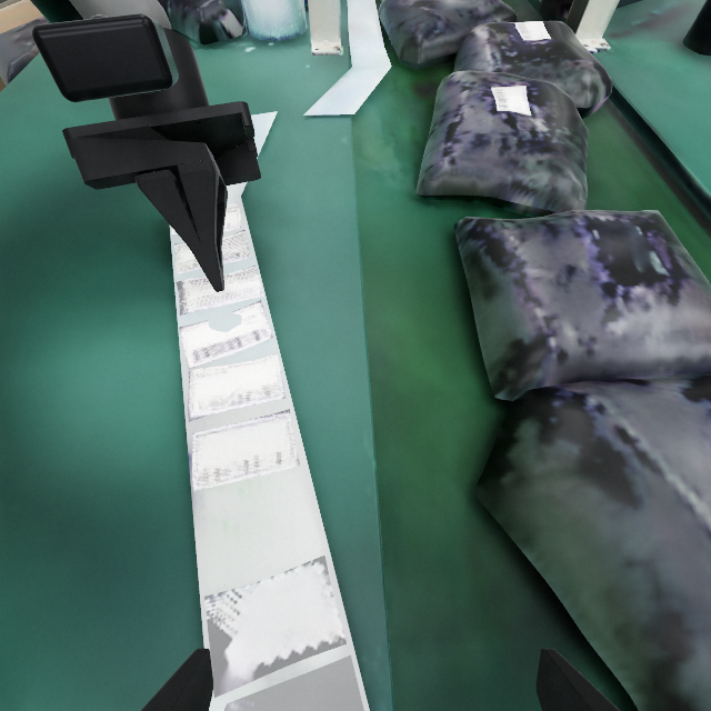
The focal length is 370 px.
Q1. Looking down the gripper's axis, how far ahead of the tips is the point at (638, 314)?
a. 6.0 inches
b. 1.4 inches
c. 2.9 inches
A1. a

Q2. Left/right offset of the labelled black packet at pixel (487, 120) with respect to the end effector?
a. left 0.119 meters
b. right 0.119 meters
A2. b

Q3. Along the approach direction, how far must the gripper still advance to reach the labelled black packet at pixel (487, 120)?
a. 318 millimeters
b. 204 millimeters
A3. a

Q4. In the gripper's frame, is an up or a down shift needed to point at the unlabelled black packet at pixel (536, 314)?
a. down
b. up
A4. b

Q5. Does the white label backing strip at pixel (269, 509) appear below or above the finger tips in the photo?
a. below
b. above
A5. b

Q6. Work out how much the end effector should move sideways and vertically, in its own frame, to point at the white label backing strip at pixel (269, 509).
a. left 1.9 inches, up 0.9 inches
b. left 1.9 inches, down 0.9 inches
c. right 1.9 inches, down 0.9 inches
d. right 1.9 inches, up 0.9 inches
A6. b

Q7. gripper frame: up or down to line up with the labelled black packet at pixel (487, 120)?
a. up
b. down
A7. a

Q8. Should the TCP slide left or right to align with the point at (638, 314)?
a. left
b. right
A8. b

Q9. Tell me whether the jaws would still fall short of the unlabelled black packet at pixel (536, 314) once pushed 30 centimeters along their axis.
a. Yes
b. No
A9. b

